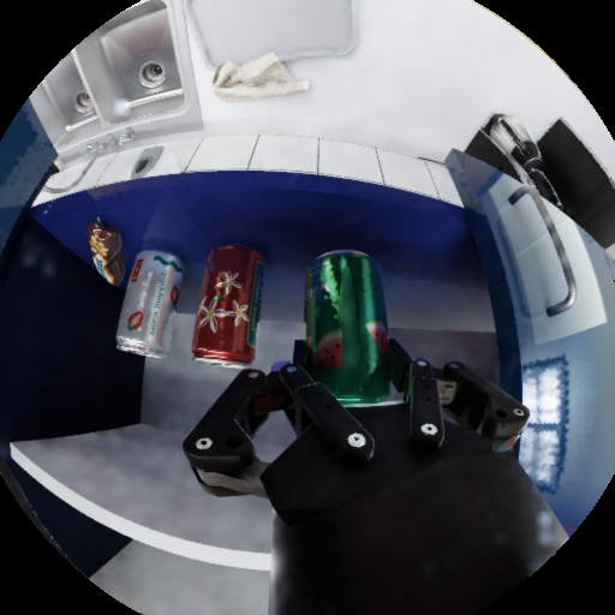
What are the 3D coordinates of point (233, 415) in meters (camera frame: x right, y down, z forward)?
(-0.028, 0.040, 0.081)

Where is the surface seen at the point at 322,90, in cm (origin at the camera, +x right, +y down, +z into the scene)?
(4.4, -63.3, 50.1)

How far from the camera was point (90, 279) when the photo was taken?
23.8cm

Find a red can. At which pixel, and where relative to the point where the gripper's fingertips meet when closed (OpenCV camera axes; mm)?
[236,286], offset (-83, -47, 19)

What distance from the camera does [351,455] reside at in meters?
0.061

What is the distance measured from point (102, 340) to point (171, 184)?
28.9 cm

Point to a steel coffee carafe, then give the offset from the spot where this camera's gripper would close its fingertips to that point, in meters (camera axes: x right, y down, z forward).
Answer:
(507, 136), offset (0.591, -0.558, 0.253)

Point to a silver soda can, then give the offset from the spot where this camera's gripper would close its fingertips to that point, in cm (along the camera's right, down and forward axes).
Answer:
[149,312], offset (-16.7, -2.5, 1.6)

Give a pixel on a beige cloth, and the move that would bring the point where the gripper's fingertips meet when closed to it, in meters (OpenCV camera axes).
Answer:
(270, 83), offset (-0.128, -0.655, 0.292)

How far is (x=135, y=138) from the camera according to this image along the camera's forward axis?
0.580 meters

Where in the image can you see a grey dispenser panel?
[155,154]

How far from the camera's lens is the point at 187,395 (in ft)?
1.279

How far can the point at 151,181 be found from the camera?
136 mm

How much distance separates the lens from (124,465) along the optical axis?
169 millimetres

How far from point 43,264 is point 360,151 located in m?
0.848

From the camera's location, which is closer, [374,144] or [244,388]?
[244,388]

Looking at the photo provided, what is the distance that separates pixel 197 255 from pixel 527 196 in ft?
1.161

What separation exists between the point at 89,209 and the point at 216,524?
0.277m

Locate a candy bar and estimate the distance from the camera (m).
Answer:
(109,240), 0.161 m

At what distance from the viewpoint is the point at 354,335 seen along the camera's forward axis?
133 mm

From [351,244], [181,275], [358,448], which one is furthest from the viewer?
[181,275]

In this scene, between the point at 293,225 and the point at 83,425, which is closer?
the point at 293,225

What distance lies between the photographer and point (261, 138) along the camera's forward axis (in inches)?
25.66
